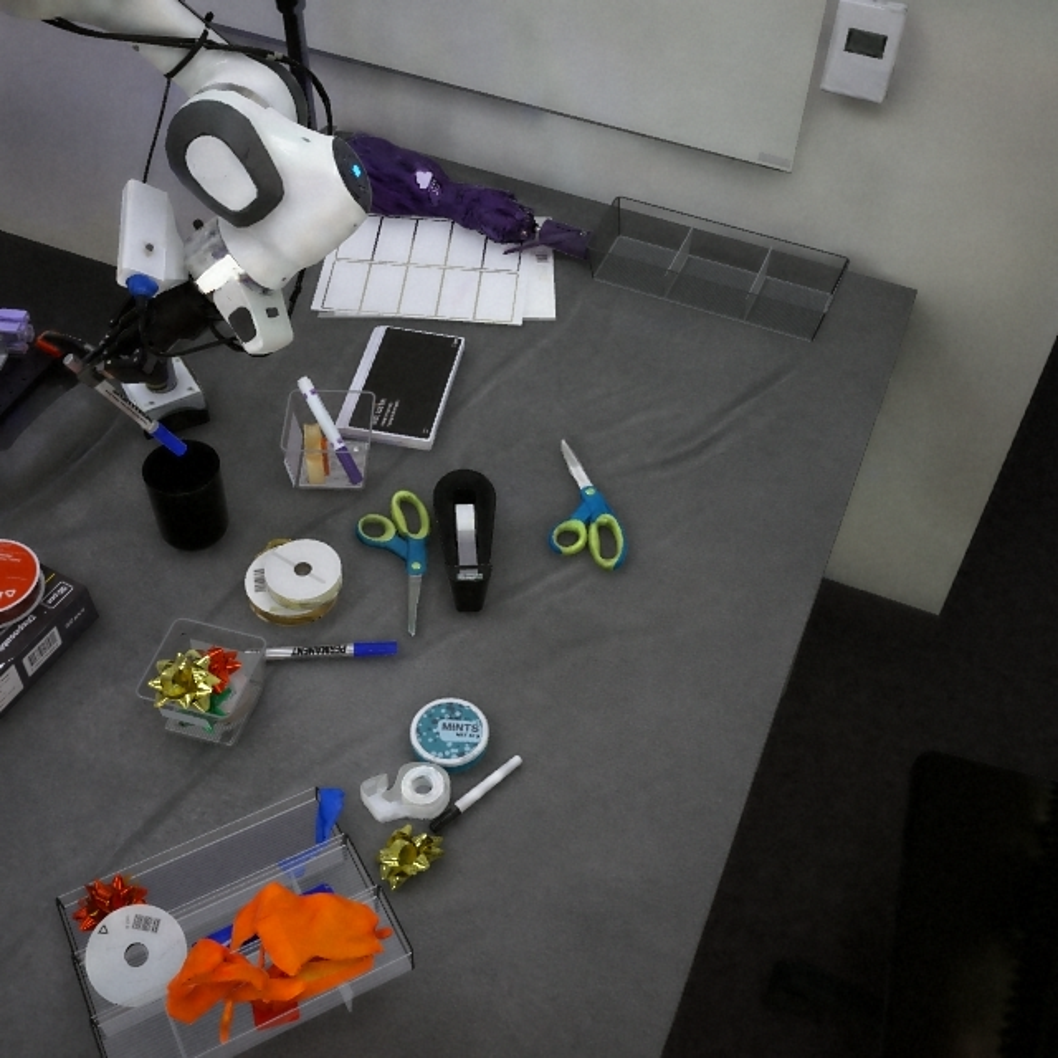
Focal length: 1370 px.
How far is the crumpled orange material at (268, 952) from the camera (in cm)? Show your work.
Actual span ≈ 17.6 cm
Opposite edges: (166, 1005), (363, 904)
Apparent span = √((363 − 166)² + (1005 − 904)²) = 221 px
Distance = focal length × actual span / apparent span = 1370 × 17.6 / 221 = 109.1 cm
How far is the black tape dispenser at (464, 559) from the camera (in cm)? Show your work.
Actual span ≈ 16.6 cm
Opposite edges: (464, 469), (464, 613)
Apparent span = 613 − 469 = 144 px
Distance = focal length × actual span / apparent span = 1370 × 16.6 / 144 = 157.9 cm
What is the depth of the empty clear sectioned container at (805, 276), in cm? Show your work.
Actual span ≈ 33.8 cm
Opposite edges: (593, 232), (832, 300)
Apparent span = √((832 − 593)² + (300 − 232)²) = 248 px
Distance = focal length × actual span / apparent span = 1370 × 33.8 / 248 = 186.7 cm
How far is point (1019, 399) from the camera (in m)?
1.943
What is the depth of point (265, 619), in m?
1.480
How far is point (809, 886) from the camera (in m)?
2.079
